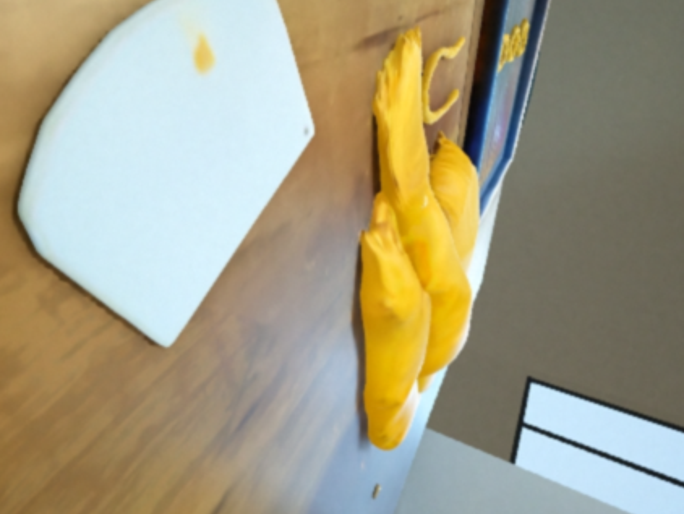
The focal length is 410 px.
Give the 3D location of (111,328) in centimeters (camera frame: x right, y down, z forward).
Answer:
(-8.6, 2.7, 14.6)

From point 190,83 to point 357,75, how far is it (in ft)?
0.499

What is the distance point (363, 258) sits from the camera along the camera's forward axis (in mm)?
354

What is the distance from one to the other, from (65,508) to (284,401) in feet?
0.522

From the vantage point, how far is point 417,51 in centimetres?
32.6

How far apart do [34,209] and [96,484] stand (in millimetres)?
113

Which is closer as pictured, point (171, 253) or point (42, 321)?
point (42, 321)

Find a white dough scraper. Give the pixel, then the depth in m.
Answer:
[188, 115], 0.154 m

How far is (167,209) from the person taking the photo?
15.4 cm

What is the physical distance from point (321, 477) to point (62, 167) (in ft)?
1.282

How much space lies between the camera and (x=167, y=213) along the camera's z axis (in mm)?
154

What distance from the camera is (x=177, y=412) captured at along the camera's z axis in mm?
188

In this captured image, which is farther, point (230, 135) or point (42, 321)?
point (230, 135)

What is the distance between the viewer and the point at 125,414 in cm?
16.0

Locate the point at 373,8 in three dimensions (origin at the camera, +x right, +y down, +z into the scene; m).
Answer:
(0.020, -0.162, 0.275)

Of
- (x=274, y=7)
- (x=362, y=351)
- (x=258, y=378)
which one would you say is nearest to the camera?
(x=274, y=7)

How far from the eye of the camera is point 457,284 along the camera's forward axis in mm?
392

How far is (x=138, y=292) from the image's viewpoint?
0.491 ft
